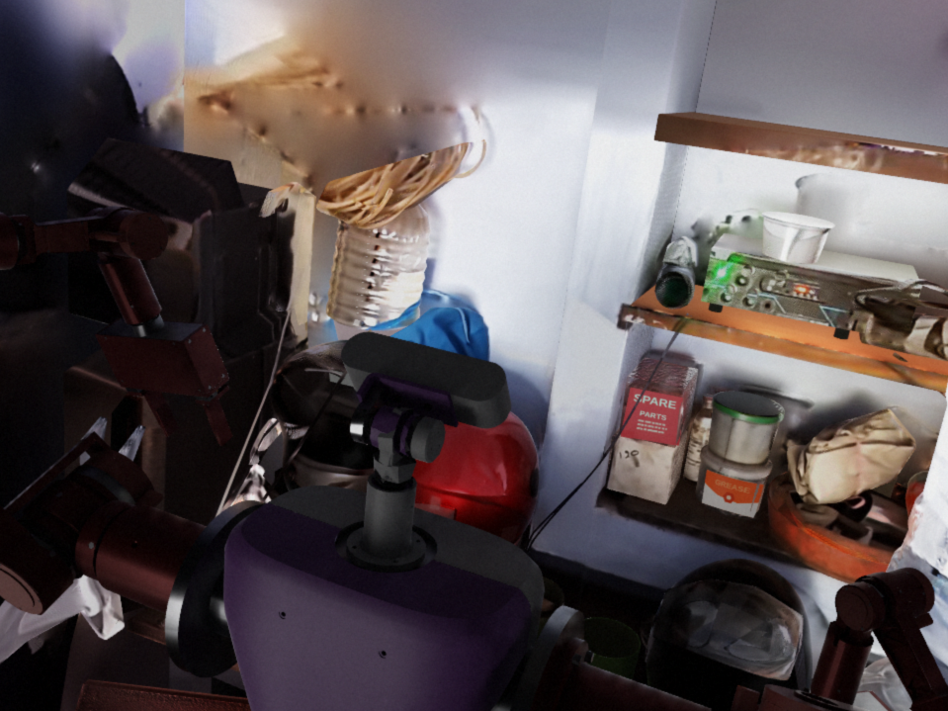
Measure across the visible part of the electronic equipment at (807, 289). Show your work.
Actual span ≈ 30.6 cm
Endpoints: (706, 272), (915, 309)
Apparent span = sqrt((915 - 706)^2 + (309 - 272)^2) = 212 px
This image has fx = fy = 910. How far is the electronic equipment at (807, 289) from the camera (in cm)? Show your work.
Depth = focal length * actual span / apparent span = 910 * 30.6 / 212 = 131.3 cm
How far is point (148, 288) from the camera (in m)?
1.122
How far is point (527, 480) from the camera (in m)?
1.450
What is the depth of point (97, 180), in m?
1.457
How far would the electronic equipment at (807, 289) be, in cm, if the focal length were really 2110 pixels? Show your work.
Depth = focal length * actual span / apparent span = 2110 * 30.6 / 212 = 304.6 cm
